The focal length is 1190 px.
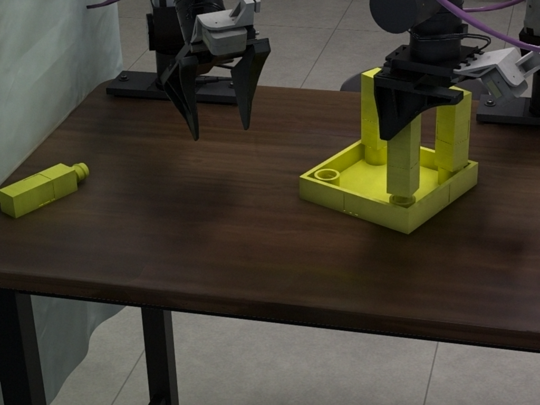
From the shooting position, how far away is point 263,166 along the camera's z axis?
1595 mm

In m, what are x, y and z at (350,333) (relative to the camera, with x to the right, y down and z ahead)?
(0.173, 0.280, 2.548)

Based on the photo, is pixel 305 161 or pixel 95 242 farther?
pixel 305 161

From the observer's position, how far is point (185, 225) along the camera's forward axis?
145.7 cm

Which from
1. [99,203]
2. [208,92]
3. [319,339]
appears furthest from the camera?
[319,339]

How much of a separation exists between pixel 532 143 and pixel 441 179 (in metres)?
0.194

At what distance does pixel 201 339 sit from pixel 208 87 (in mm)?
878

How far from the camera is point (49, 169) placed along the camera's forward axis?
5.053ft

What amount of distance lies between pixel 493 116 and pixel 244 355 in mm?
991

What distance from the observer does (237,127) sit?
1711 mm

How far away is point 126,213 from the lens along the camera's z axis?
58.60 inches

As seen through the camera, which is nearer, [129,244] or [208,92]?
[129,244]

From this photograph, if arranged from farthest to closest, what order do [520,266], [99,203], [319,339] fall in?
[319,339] > [99,203] > [520,266]

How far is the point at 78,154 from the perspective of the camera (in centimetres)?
164.7

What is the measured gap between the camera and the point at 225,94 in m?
1.776

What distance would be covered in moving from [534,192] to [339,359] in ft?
3.392

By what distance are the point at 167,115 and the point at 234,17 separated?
1.454ft

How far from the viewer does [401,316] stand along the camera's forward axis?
49.81 inches

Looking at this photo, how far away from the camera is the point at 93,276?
1.358 meters

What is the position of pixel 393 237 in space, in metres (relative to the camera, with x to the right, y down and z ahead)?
(0.147, 0.041, 1.416)

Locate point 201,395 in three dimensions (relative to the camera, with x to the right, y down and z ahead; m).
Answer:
(-0.137, 0.384, 2.371)

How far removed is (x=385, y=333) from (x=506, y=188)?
0.296m

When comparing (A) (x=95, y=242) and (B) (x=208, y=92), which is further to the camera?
(B) (x=208, y=92)
